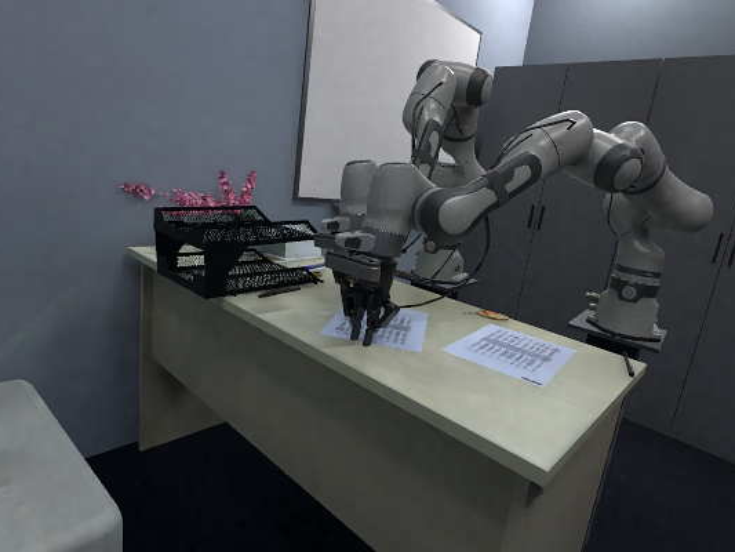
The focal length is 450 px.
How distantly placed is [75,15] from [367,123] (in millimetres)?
1165

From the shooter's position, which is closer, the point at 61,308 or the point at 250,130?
the point at 61,308

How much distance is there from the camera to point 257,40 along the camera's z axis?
1646mm

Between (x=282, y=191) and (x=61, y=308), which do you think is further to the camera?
(x=282, y=191)

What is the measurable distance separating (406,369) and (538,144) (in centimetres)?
49.1

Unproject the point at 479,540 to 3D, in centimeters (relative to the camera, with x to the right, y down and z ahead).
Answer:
(18.2, 42.7, 71.4)

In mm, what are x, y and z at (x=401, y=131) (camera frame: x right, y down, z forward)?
(181, -744, 2294)

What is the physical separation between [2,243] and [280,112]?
100.4cm

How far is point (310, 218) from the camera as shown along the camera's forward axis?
2.03 meters

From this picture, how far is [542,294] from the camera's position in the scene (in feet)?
8.44

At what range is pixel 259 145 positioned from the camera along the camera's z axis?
1.76 metres

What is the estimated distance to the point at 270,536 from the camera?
4.398 ft

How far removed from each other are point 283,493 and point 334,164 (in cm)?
134.2

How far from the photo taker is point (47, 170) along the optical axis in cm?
130.9

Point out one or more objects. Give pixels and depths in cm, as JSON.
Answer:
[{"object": "white printed sheet", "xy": [476, 348], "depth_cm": 96.0}]

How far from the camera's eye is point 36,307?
1.37 meters

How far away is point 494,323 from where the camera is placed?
3.799 ft
